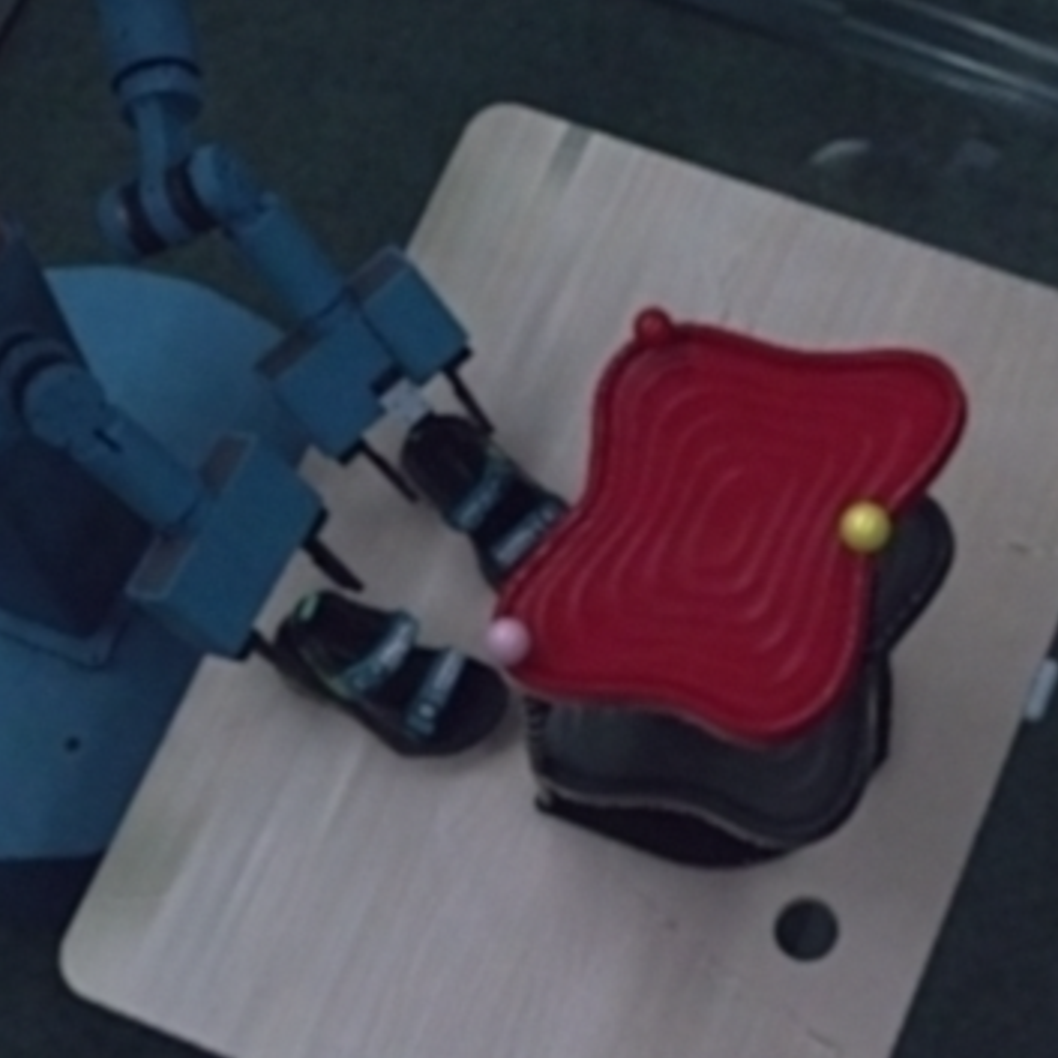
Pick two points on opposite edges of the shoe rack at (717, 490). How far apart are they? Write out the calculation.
Actual span ≈ 26.1 cm
Edge pixels: (551, 527), (899, 641)
Span in the image = √((899 - 551)² + (641 - 527)²) = 366 px
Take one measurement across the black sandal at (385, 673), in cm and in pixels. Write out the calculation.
Actual span ≈ 17.5 cm
Edge pixels: (288, 613), (488, 736)
Span in the image = √((488 - 288)² + (736 - 613)²) = 235 px
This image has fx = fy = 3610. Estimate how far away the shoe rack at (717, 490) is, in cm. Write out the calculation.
Depth = focal length × actual span / span in the image = 3610 × 26.1 / 366 = 257.4 cm
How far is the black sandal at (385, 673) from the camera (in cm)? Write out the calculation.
Depth = focal length × actual span / span in the image = 3610 × 17.5 / 235 = 268.8 cm
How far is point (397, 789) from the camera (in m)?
2.710
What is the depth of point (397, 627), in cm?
267.5
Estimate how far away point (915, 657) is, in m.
2.732
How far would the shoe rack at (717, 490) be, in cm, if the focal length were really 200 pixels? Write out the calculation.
Depth = focal length × actual span / span in the image = 200 × 26.1 / 366 = 14.3 cm
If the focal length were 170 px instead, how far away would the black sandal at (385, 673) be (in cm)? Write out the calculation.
Depth = focal length × actual span / span in the image = 170 × 17.5 / 235 = 12.7 cm
